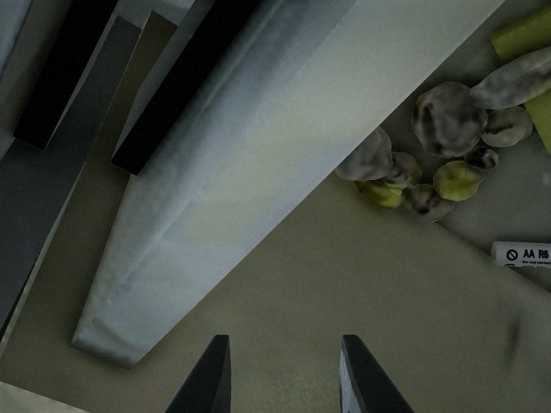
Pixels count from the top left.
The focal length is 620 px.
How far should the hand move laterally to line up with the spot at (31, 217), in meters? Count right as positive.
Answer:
-0.084
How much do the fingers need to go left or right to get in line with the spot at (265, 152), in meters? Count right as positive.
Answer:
-0.004
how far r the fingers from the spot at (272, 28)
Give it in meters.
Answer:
0.078
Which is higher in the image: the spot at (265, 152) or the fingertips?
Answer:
the spot at (265, 152)
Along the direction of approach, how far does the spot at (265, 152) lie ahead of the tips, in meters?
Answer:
0.026
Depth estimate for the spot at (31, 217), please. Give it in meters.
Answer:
0.209
